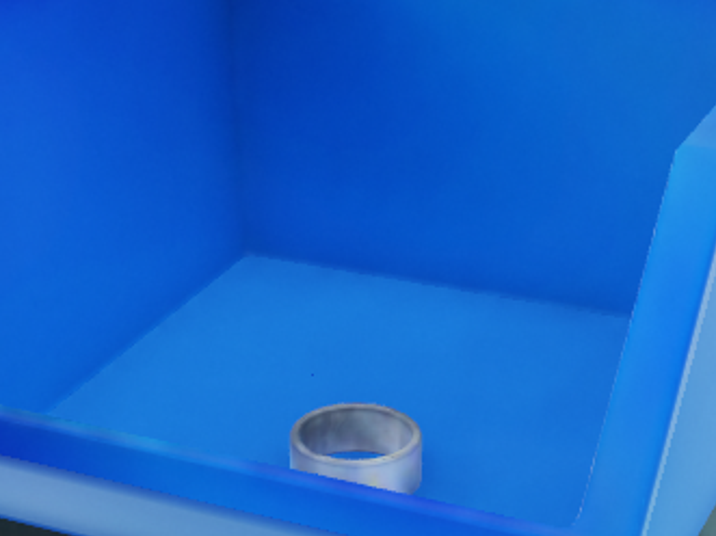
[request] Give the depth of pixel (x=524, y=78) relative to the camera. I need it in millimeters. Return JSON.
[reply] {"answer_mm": 317}
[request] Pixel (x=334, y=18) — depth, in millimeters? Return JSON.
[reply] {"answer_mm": 328}
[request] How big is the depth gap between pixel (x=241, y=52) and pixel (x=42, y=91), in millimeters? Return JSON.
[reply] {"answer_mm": 51}
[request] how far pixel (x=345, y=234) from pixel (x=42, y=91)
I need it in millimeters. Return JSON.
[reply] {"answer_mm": 71}
